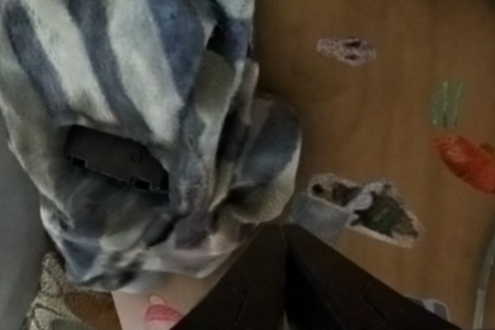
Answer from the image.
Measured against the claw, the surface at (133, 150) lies left.
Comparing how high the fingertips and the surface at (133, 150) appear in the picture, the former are lower.
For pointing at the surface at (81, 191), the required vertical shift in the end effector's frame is down.
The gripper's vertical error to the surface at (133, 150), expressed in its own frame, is 1.6 cm down.
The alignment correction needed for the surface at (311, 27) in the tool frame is 2.5 cm right and 4.5 cm up.
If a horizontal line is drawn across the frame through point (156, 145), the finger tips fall below it.
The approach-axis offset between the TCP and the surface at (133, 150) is 12.4 cm.
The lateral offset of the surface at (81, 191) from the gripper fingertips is 9.4 cm left.
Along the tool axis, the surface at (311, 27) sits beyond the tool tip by 12.7 cm.
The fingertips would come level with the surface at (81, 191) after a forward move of 12.5 cm.
